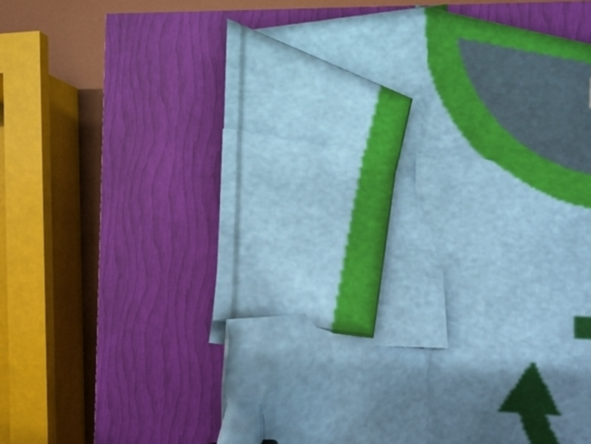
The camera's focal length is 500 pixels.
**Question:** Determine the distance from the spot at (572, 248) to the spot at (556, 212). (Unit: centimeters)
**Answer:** approx. 1.5 cm

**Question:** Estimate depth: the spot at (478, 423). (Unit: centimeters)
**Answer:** approx. 19.4 cm

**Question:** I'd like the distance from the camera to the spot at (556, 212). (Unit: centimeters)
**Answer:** approx. 19.8 cm

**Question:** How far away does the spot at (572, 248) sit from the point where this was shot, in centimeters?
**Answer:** approx. 19.6 cm

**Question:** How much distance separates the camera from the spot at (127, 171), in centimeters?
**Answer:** approx. 22.5 cm

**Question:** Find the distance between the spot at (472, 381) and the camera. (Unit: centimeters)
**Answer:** approx. 19.4 cm

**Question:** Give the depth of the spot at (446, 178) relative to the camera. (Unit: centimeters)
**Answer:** approx. 20.1 cm

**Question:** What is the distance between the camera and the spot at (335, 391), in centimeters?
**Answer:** approx. 17.7 cm

